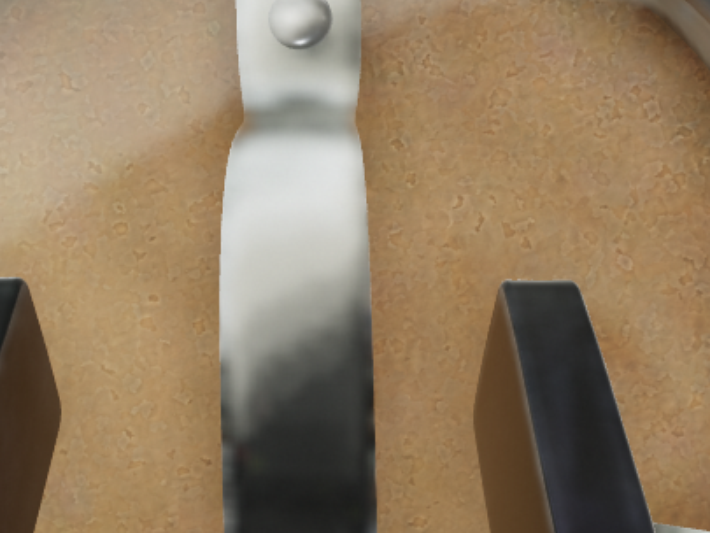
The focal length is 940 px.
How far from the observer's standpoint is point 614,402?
0.251 ft

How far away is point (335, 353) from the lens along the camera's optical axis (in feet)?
0.31

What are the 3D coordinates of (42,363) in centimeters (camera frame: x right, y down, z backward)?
(-3.1, 1.0, -9.1)

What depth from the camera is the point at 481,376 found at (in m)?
0.10

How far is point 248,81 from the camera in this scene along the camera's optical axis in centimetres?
12.8

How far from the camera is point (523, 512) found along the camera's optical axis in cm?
7.8

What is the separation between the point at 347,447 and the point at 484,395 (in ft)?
0.05

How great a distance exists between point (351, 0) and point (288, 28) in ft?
0.03

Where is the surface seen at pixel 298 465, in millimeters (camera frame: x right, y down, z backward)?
(-6, 20, -94)

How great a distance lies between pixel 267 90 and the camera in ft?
0.42

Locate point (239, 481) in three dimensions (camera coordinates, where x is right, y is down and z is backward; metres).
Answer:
(-0.012, 0.022, -0.094)

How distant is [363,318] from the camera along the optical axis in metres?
0.10

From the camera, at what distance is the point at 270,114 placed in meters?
0.12

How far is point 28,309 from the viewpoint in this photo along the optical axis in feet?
0.28
